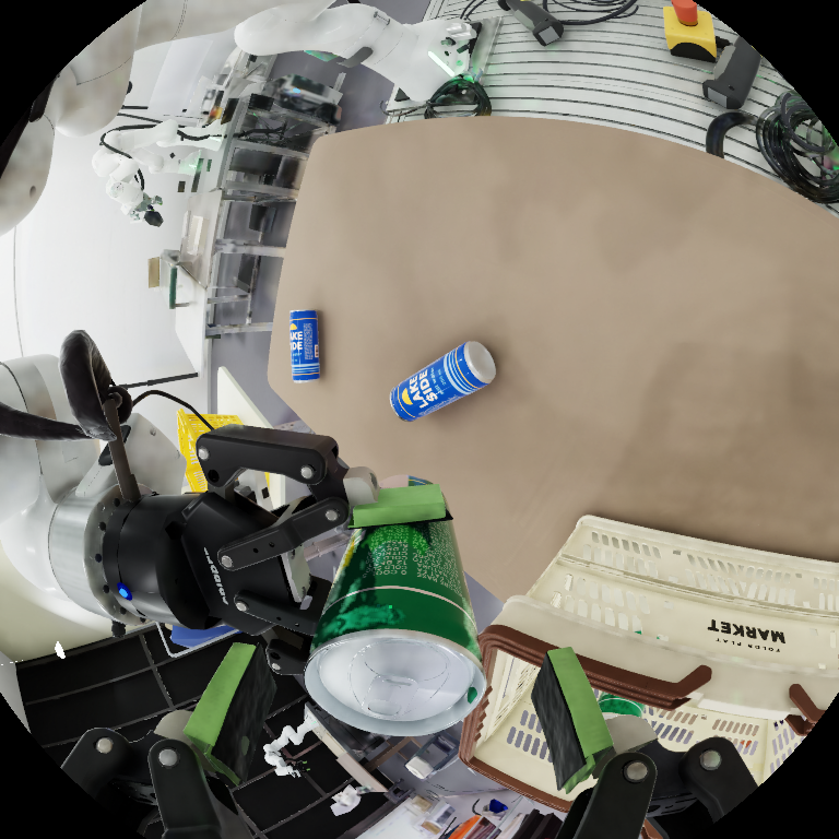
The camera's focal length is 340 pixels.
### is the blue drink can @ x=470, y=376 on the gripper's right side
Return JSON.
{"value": true}

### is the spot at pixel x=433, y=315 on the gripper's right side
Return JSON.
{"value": true}

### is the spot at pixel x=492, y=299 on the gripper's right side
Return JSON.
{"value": true}

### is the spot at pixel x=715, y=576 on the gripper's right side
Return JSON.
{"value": true}

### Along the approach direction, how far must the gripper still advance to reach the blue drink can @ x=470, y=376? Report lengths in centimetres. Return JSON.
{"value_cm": 28.3}

